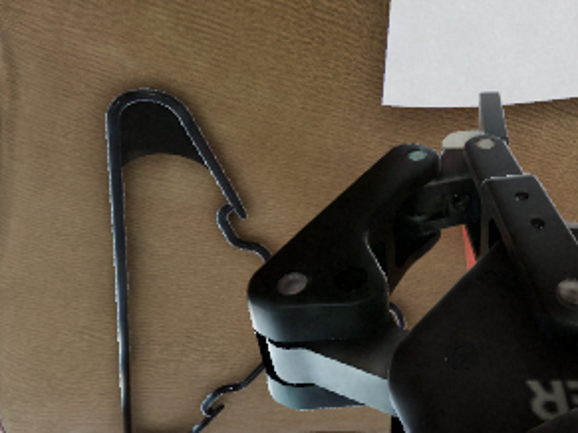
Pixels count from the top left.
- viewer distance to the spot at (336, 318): 8 cm
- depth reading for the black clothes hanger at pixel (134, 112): 31 cm
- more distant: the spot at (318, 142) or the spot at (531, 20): the spot at (318, 142)
